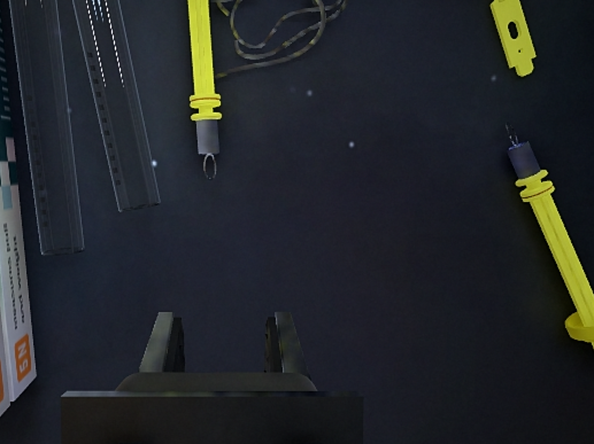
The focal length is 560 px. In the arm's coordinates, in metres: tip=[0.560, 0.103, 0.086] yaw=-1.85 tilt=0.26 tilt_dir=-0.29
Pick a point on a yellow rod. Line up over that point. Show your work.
Yellow rod: pixel (576, 278)
Spot straight below the gripper: (226, 272)
Offset right in the image ~ 0.157 m
Offset up in the image ~ -0.001 m
Image right, in the arm's axes = (cos(yaw), sin(yaw)) = (cos(-1.85), sin(-1.85)) = (-0.276, -0.961)
Image up, in the arm's axes = (-sin(yaw), cos(yaw)) = (0.961, -0.276)
Move = offset right * image right + offset up * image up = 0.157 * (-0.276, -0.961) + (-0.001) * (0.961, -0.276) = (-0.044, -0.151) m
New position = tip + move = (0.560, 0.103) + (-0.044, -0.151) = (0.516, -0.048) m
Length of the move = sqrt((-0.044)**2 + (-0.151)**2) = 0.157 m
Already lined up (within 0.02 m)? 0.157 >= 0.02, so no
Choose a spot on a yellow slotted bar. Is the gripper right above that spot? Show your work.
Yellow slotted bar: pixel (506, 8)
Spot straight below the gripper: (226, 272)
Offset right in the image ~ 0.119 m
Offset up in the image ~ 0.114 m
Image right, in the arm's axes = (cos(yaw), sin(yaw)) = (cos(-1.85), sin(-1.85)) = (-0.276, -0.961)
Image up, in the arm's axes = (-sin(yaw), cos(yaw)) = (0.961, -0.276)
Move = offset right * image right + offset up * image up = 0.119 * (-0.276, -0.961) + 0.114 * (0.961, -0.276) = (0.077, -0.146) m
New position = tip + move = (0.560, 0.103) + (0.077, -0.146) = (0.637, -0.043) m
Length of the move = sqrt(0.077**2 + (-0.146)**2) = 0.165 m
Lined up (within 0.02 m)? 0.165 >= 0.02, so no
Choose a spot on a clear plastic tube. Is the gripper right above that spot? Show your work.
Clear plastic tube: pixel (115, 107)
Spot straight below the gripper: (226, 272)
Offset right in the image ~ -0.046 m
Offset up in the image ~ 0.073 m
Image right, in the arm's axes = (cos(yaw), sin(yaw)) = (cos(-1.85), sin(-1.85)) = (-0.276, -0.961)
Image up, in the arm's axes = (-sin(yaw), cos(yaw)) = (0.961, -0.276)
Move = offset right * image right + offset up * image up = -0.046 * (-0.276, -0.961) + 0.073 * (0.961, -0.276) = (0.083, 0.024) m
New position = tip + move = (0.560, 0.103) + (0.083, 0.024) = (0.643, 0.127) m
Length of the move = sqrt(0.083**2 + 0.024**2) = 0.086 m
Lined up (within 0.02 m)? 0.086 >= 0.02, so no
